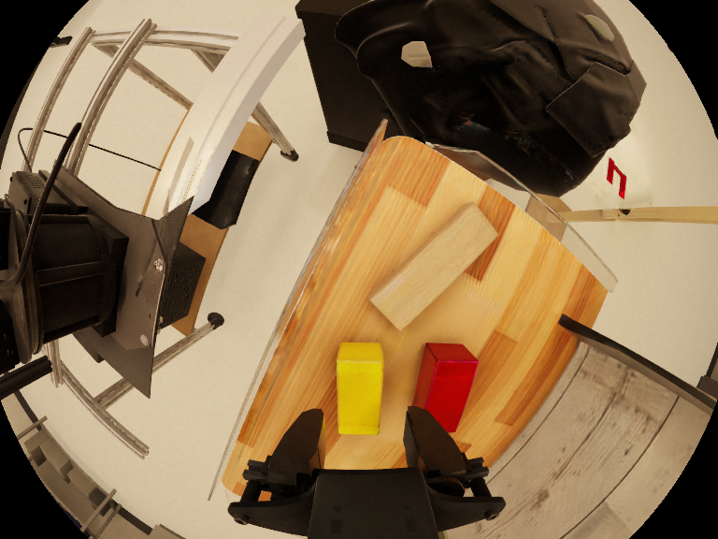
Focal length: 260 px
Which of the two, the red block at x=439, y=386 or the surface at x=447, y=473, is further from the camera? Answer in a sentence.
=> The red block at x=439, y=386 is deeper.
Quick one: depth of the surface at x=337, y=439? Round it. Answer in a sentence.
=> The surface at x=337, y=439 sits about 0.19 meters away.
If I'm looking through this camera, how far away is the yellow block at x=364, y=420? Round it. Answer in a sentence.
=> That's 0.15 meters.
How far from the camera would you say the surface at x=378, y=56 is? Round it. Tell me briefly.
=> Maybe 0.22 meters.
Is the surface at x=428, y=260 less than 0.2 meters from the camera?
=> yes
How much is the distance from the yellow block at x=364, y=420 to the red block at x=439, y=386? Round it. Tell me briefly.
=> Looks like 0.05 meters.
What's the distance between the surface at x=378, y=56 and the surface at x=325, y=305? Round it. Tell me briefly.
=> Somewhere around 0.26 meters.
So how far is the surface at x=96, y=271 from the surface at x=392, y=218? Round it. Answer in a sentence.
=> They're about 0.21 meters apart.
